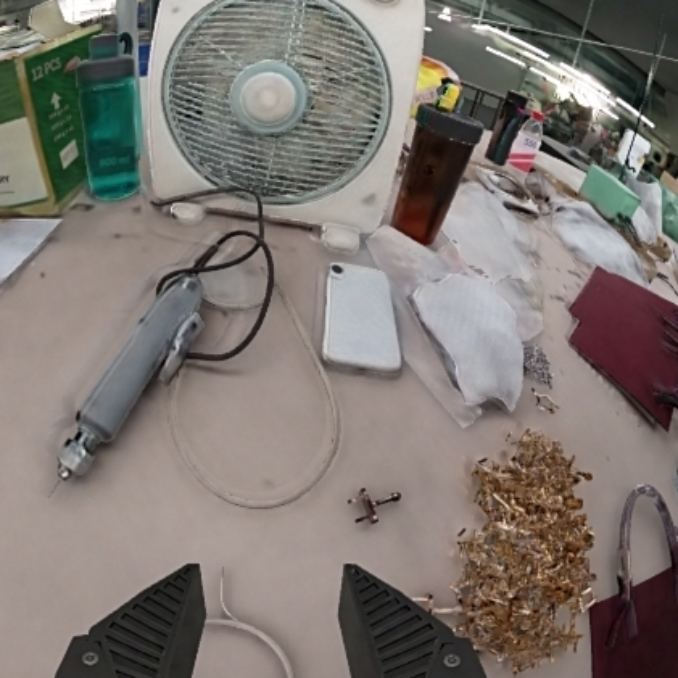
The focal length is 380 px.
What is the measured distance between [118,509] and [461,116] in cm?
55.9

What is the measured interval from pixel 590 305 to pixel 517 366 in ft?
0.981

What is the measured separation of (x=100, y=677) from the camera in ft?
0.168

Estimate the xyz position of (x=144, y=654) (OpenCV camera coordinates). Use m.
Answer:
(-0.046, 0.082, 0.064)

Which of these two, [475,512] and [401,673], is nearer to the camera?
[401,673]

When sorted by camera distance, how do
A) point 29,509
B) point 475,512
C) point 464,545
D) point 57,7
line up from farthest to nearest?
point 57,7, point 475,512, point 464,545, point 29,509

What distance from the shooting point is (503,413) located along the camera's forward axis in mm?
343

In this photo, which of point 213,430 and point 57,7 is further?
point 57,7

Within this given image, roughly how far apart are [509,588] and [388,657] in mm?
198

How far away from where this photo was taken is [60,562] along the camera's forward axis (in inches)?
6.46

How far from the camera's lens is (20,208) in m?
0.384

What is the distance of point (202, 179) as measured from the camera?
423mm

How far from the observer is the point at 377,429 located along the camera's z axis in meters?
0.299

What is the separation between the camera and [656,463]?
0.349 metres

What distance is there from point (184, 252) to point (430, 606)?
16.21 inches

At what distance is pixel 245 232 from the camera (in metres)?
0.368

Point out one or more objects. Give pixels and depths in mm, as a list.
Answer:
- crumpled white sheet (472,361): 353 mm
- dark tumbler (422,189): 448 mm
- dark red bag panel (606,614): 213 mm
- white box fan (287,110): 356 mm
- white phone (347,318): 364 mm

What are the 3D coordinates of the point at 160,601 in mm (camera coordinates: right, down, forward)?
(-49, 78, 84)
